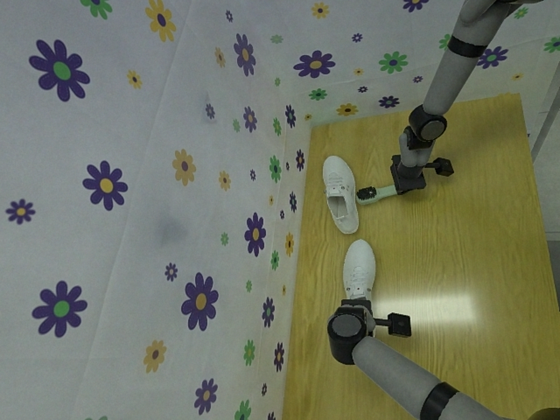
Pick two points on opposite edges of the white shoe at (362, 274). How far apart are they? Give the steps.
Actual span ≈ 8.4 cm
Endpoints: (343, 273), (375, 275)
Span in the image = √((375 − 343)² + (275 − 273)²) = 32 px
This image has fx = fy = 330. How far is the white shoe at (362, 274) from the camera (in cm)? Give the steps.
Depth = focal length × actual span ÷ span in the image = 330 × 8.4 ÷ 32 = 86.6 cm
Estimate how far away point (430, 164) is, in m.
0.816
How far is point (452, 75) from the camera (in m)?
0.605
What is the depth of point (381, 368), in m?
0.467
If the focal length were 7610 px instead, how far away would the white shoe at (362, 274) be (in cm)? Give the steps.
Depth = focal length × actual span ÷ span in the image = 7610 × 8.4 ÷ 32 = 1997.6 cm
